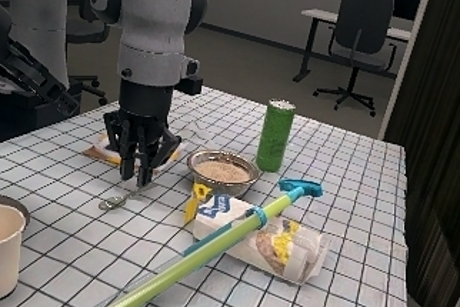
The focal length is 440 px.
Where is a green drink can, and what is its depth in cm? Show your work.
Pixel: (276, 120)
Edge pixels: (265, 171), (283, 100)
Apparent size = sqrt((283 - 265)**2 + (171 - 100)**2) = 73 px
Real size ~ 14.6 cm
Depth = focal length * real size / apparent size = 440 * 14.6 / 73 = 88.0 cm
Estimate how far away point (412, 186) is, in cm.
140.9
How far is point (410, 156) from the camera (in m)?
1.41
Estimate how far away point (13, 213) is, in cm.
47.8
